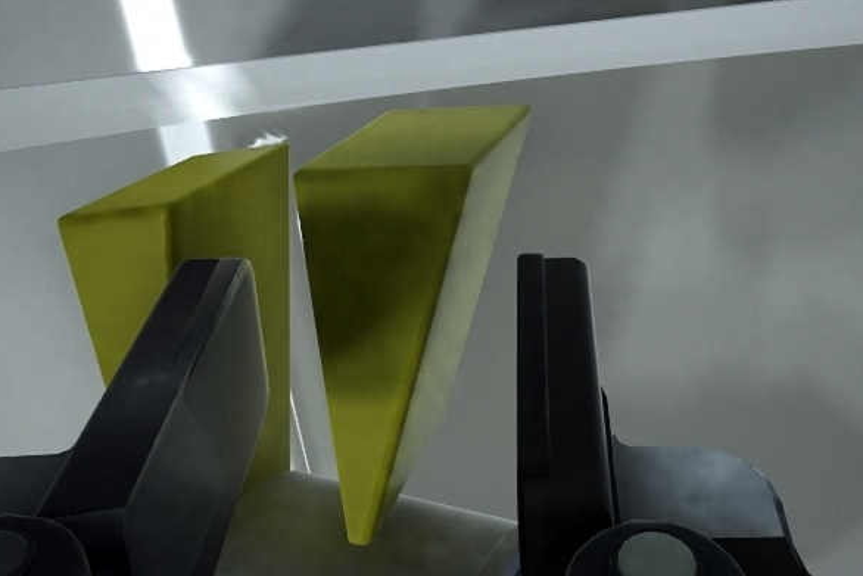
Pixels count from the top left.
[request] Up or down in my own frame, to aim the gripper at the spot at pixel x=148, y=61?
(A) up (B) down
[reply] (A) up
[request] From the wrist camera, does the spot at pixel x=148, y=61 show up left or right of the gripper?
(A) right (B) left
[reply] (B) left
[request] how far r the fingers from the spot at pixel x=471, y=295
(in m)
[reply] 0.024 m
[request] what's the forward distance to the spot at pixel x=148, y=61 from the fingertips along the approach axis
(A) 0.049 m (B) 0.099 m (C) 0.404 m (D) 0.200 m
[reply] (A) 0.049 m
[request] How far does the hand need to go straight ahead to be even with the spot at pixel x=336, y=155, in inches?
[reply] 0.4 in
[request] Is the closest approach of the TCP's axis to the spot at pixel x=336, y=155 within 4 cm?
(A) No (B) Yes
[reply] (B) Yes
